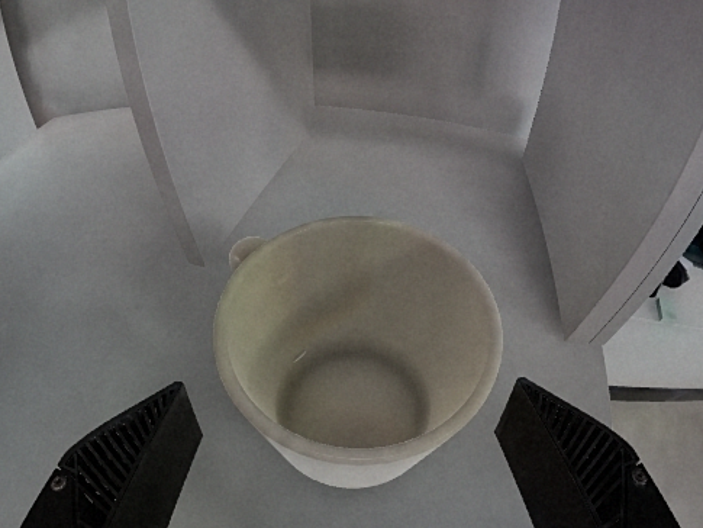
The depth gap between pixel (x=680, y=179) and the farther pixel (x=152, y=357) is 3.3in.
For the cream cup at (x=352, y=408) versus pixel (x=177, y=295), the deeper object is pixel (x=177, y=295).
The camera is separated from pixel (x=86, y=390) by 6.1in.
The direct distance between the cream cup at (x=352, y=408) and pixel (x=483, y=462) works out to 2.9in.
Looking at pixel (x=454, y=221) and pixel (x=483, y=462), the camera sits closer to pixel (x=483, y=462).
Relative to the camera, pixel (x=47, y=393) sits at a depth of 5.8in.
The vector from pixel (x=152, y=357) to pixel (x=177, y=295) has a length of 1.9in.
